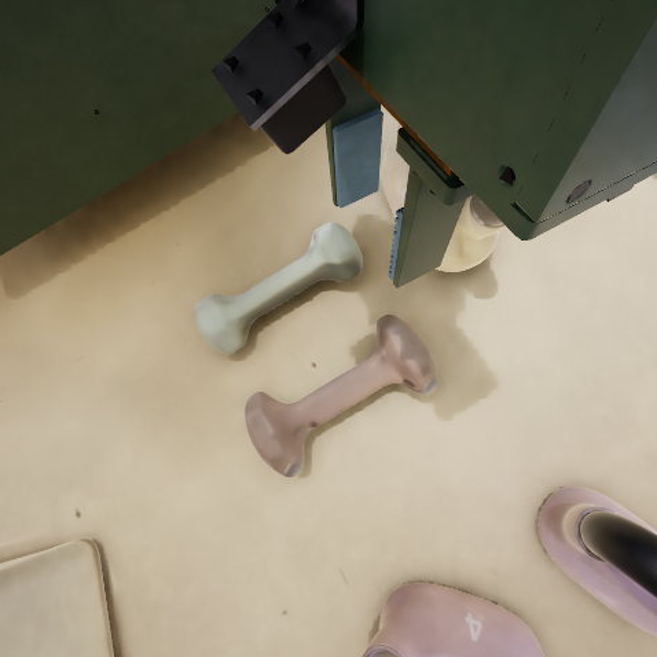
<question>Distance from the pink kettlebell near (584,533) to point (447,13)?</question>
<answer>Approximately 10.7 inches.</answer>
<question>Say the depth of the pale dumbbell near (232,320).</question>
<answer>Roughly 14.3 inches from the viewpoint.</answer>
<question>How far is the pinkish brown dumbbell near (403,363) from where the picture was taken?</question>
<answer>Estimated at 12.6 inches.</answer>
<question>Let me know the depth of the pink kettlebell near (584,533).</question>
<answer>9.5 inches, roughly.</answer>
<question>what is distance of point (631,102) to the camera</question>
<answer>About 2.4 inches.</answer>
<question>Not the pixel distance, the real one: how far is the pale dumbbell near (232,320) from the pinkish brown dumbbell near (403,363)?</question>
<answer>approx 5.9 inches</answer>
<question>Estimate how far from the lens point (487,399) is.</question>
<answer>I'd estimate 14.6 inches.</answer>
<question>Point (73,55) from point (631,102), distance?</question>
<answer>That's roughly 13.6 inches.</answer>
